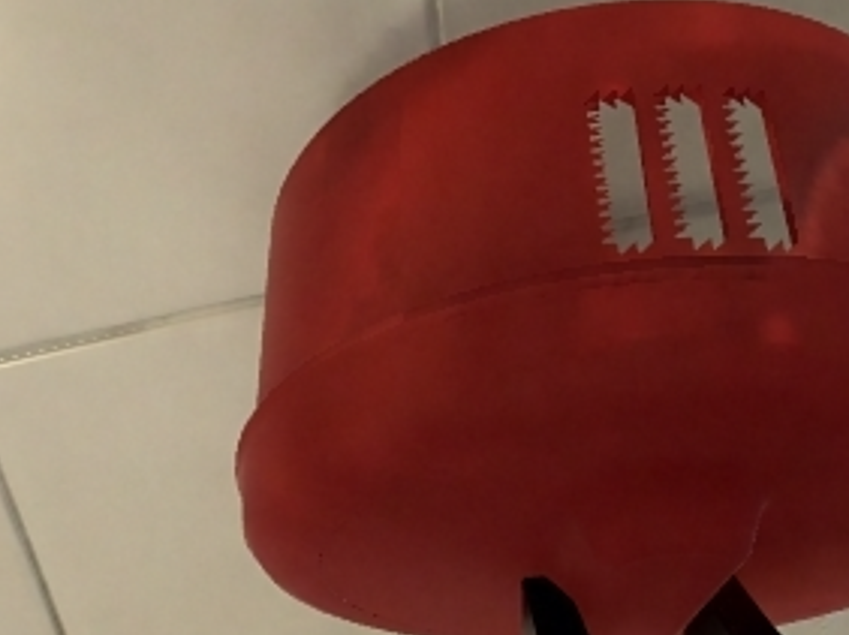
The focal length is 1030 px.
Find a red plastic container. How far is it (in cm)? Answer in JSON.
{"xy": [721, 422], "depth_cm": 11.7}
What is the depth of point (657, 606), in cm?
15.2
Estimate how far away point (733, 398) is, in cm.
11.3
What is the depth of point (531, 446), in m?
0.122
